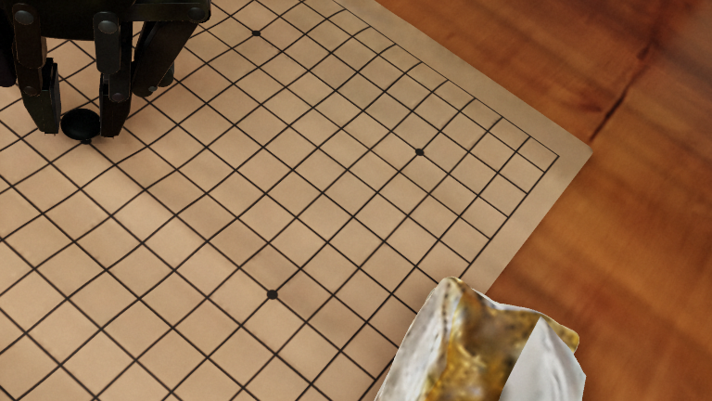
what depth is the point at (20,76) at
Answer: 346 millimetres
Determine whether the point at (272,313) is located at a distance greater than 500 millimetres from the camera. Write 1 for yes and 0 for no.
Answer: 0
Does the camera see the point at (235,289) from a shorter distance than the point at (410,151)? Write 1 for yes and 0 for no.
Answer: 1
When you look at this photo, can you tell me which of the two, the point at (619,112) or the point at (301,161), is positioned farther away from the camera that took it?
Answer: The point at (619,112)
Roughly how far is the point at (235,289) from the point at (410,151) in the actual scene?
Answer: 148 millimetres
